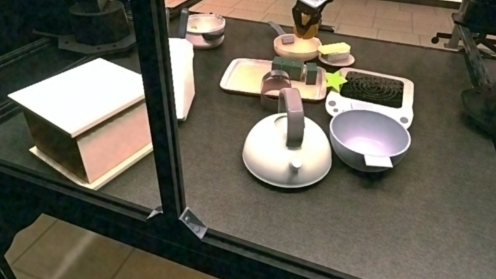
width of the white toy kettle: 12.2 cm
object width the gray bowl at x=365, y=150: 12.1 cm
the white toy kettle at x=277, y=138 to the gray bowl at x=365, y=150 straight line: 17.1 cm
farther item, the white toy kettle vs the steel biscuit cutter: The steel biscuit cutter
